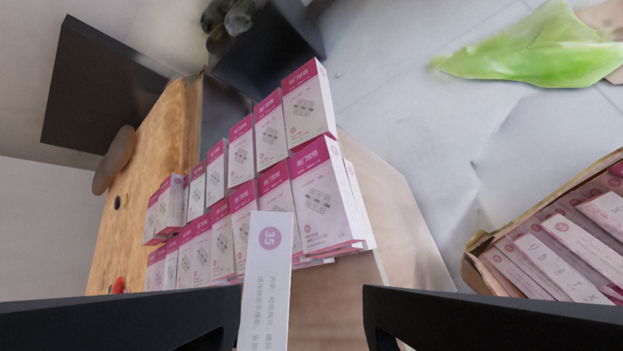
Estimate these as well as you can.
Which way to the surface at (283, 220) from the tool tip, left or right?
(A) right
(B) left
Answer: B
To point directly at the surface at (283, 220), which way does the arm need to shift in the wrist camera view, upward or downward?
(A) up
(B) down
Answer: A
Quick one: is the surface at (273, 265) leftward of the tool tip?
(A) Yes
(B) No
Answer: A
How distant is the surface at (233, 228) from the gripper fingertips?
(A) 275 mm
(B) 415 mm
Answer: A
How far does the arm still need to advance before the fingertips are even with the surface at (283, 220)?
(A) 265 mm
(B) 31 mm
(C) 63 mm
(D) 129 mm
Answer: C
